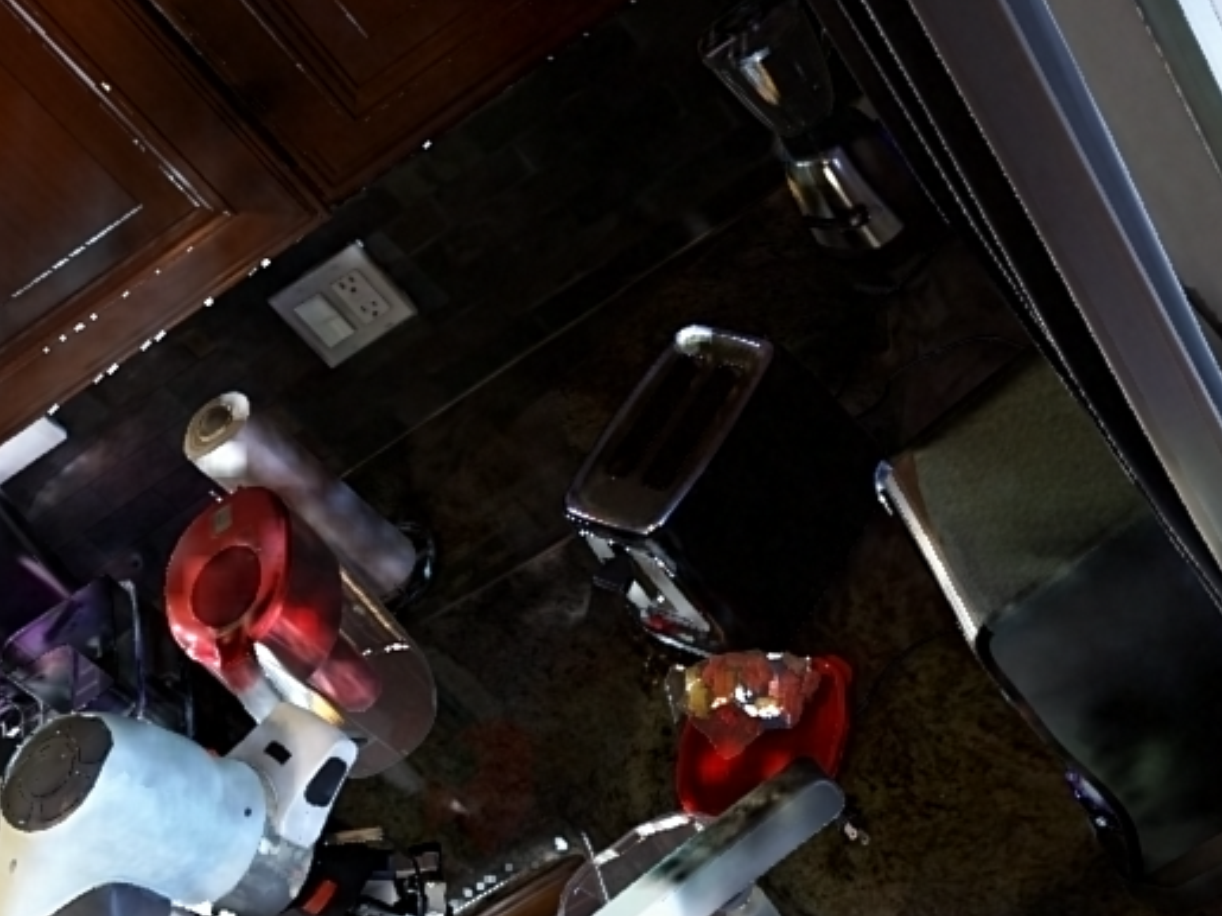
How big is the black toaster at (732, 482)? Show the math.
True size ≈ 28.6 cm
Edge pixels: (634, 621), (812, 372)
Size in the image = √((812 − 634)² + (621 − 372)²) = 306 px
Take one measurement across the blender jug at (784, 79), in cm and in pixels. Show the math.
True size ≈ 14.4 cm
Edge pixels: (736, 0), (814, 127)
Size in the image = √((814 − 736)² + (127 − 0)²) = 149 px
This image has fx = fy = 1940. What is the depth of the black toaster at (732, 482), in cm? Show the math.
Depth = focal length × true size / size in the image = 1940 × 28.6 / 306 = 181.3 cm
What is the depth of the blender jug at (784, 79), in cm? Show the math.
Depth = focal length × true size / size in the image = 1940 × 14.4 / 149 = 187.5 cm
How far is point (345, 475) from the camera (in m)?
2.248
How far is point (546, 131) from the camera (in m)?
2.038
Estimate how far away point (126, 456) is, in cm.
217.1
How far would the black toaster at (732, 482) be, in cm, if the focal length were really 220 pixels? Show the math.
Depth = focal length × true size / size in the image = 220 × 28.6 / 306 = 20.6 cm
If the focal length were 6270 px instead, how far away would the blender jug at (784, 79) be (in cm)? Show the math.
Depth = focal length × true size / size in the image = 6270 × 14.4 / 149 = 606.0 cm
